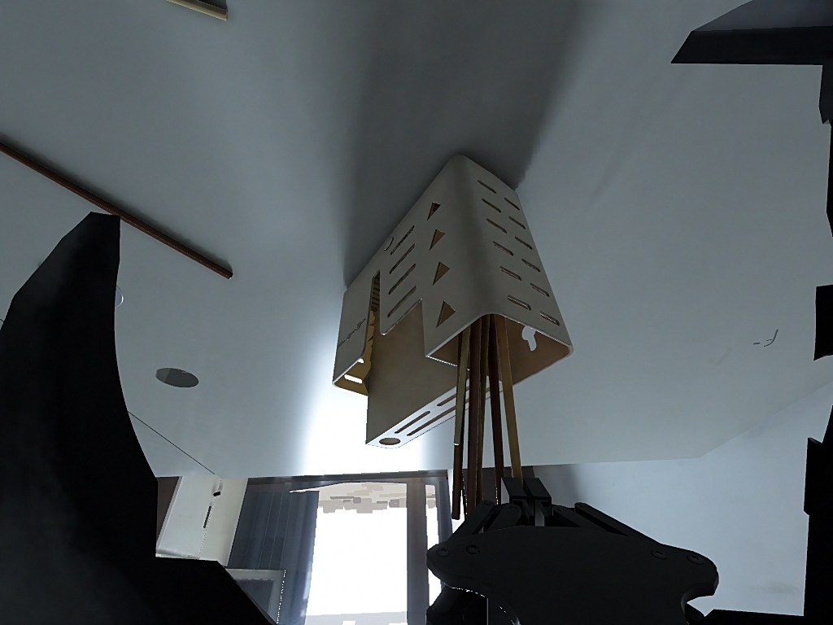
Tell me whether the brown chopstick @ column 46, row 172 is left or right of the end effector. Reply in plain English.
The brown chopstick @ column 46, row 172 is positioned to the gripper's left.
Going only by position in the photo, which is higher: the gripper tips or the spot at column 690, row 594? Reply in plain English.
The gripper tips are higher in the photo.
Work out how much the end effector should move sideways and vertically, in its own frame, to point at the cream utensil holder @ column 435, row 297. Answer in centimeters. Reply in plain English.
The in-plane displacement from the gripper axis to the cream utensil holder @ column 435, row 297 amounts to 4.1 centimeters to the left and 10.1 centimeters up.
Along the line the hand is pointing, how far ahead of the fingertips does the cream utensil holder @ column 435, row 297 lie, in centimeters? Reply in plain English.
The cream utensil holder @ column 435, row 297 lies ahead of the gripper tips, along the gripper axis, by 5.0 centimeters.
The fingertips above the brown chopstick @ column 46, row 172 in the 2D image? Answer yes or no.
No.
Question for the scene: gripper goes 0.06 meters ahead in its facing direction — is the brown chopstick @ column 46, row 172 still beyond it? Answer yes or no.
yes
